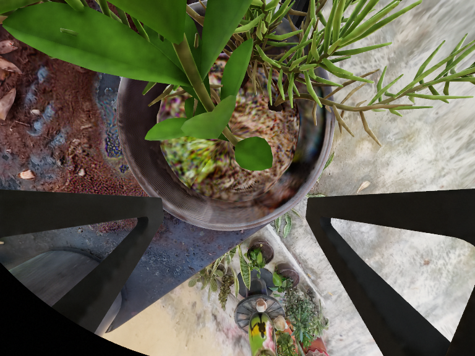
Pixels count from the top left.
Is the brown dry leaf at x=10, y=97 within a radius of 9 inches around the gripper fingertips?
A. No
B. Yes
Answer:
A
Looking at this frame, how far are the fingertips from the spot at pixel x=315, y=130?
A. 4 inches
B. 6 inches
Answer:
A
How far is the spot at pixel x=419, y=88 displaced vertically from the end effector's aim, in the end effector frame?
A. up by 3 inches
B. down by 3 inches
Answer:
A
